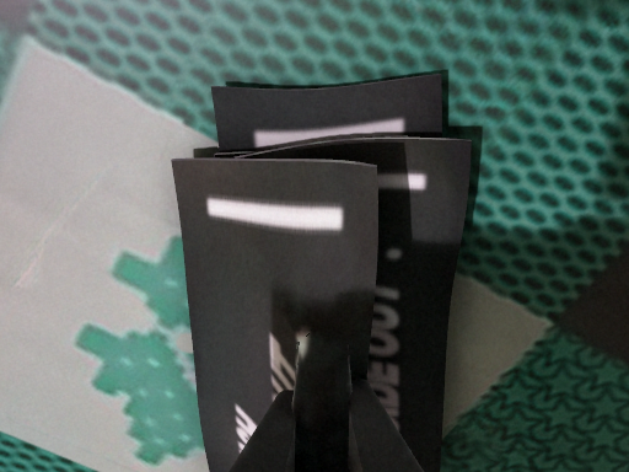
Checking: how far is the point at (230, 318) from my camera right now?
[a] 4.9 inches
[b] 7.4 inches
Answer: a
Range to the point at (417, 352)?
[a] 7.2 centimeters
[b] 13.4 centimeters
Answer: b
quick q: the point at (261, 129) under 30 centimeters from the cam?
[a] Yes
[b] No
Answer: a
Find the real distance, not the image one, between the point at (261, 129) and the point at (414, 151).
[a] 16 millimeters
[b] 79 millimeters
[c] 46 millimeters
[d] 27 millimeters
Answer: d
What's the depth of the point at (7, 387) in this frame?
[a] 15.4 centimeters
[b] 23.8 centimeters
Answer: a
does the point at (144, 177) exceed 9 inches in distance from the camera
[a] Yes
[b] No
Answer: b
